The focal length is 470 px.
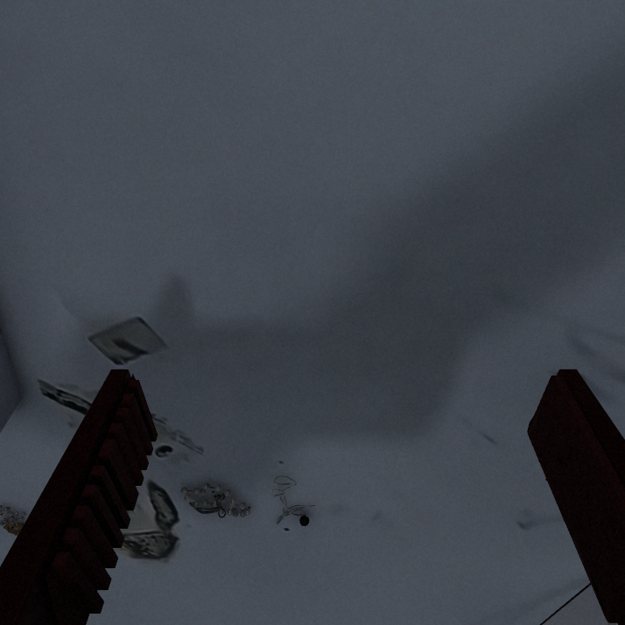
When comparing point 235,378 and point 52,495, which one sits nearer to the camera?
point 52,495

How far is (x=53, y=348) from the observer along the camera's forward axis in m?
0.221

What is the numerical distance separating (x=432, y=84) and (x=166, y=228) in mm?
107

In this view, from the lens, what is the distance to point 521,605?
0.412 meters

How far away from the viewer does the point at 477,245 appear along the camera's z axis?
0.186 meters

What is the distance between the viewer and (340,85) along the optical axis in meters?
0.149

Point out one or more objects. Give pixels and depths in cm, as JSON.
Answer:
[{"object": "grey beaded jewellery", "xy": [243, 515], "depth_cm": 30.7}]

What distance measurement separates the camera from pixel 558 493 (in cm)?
10.2

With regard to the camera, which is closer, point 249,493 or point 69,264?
point 69,264

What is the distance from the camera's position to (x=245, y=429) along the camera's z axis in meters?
0.258

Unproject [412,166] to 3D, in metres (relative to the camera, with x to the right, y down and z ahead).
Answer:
(0.035, -0.051, 0.166)

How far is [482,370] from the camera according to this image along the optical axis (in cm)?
22.9

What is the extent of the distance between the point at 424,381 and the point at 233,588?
0.905 ft

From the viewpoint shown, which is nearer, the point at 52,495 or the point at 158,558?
the point at 52,495

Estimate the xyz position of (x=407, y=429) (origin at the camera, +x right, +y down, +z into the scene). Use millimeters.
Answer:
(52, 64, 258)

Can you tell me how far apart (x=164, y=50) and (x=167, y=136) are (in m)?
0.026

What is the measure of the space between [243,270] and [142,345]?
6.6 centimetres

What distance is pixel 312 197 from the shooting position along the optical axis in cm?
17.3
